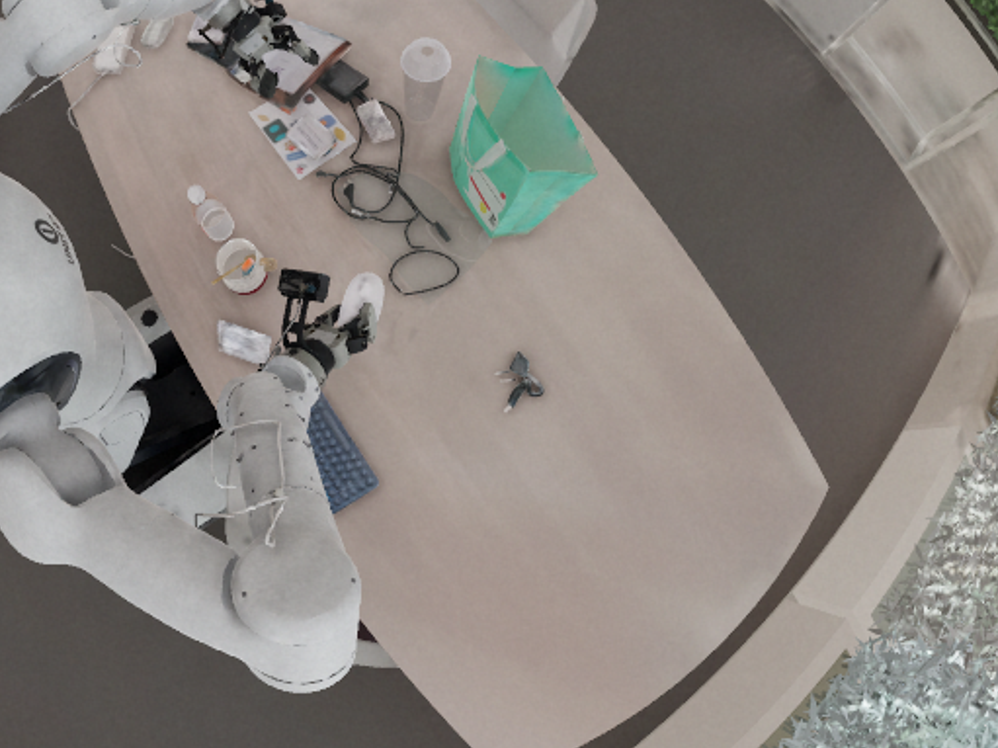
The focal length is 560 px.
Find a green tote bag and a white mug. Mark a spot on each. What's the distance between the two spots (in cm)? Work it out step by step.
Green tote bag: at (508, 110), depth ≈ 101.5 cm
White mug: at (227, 258), depth ≈ 100.0 cm
Gap across the image ≈ 60.6 cm
Depth gap = 101.5 − 100.0 = 1.5 cm
Straight-line distance = √(gap across the image² + depth gap²) = √(60.6² + 1.5²) = 60.6 cm
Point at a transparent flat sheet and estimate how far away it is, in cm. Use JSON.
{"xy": [440, 264], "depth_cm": 105.2}
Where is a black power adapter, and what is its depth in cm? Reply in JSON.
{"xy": [340, 75], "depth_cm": 109.9}
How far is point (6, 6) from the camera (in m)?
0.387
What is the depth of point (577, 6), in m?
1.134
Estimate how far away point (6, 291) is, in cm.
41.8
